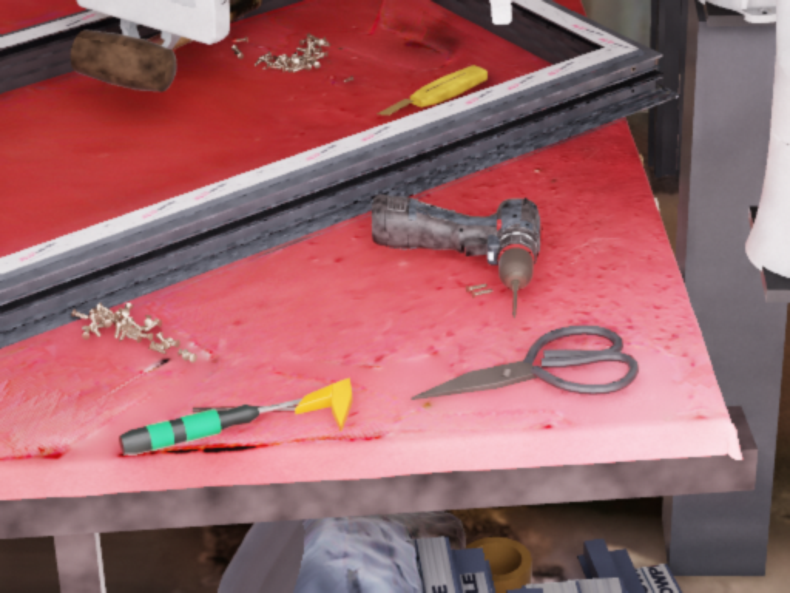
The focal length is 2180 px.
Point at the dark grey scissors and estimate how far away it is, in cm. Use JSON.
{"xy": [559, 355], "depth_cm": 214.3}
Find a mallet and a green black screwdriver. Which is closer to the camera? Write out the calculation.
Mallet: pixel (127, 65), depth ≈ 252.4 cm
Green black screwdriver: pixel (181, 431), depth ≈ 203.5 cm
Comparison: 203.5 < 252.4
Answer: green black screwdriver
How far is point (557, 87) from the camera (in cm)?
255.7
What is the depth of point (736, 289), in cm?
292.6
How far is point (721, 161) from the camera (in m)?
2.826
